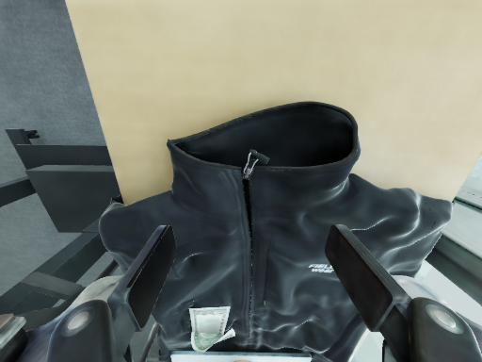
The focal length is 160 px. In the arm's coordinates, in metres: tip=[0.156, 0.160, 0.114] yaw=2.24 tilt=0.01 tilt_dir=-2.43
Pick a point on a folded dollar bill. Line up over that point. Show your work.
Folded dollar bill: at (206, 319)
Going straight down, the gripper lands at: (246, 177)
Error right in the image ≈ -0.066 m
Error up in the image ≈ -0.273 m
Image right, in the arm's axes = (cos(yaw), sin(yaw)) = (cos(2.24), sin(2.24)) = (-0.620, 0.784)
Image up, in the arm's axes = (-sin(yaw), cos(yaw)) = (-0.784, -0.620)
Move = error right × image right + error up × image up = -0.066 × (-0.620, 0.784) + (-0.273) × (-0.784, -0.620) = (0.255, 0.118) m
Goal = tip + move = (0.156, 0.160) + (0.255, 0.118) = (0.411, 0.278) m
Distance to move = √(0.255² + 0.118²) = 0.281 m
Lined up before the move (within 0.02 m)? 0.281 ≥ 0.02, so no
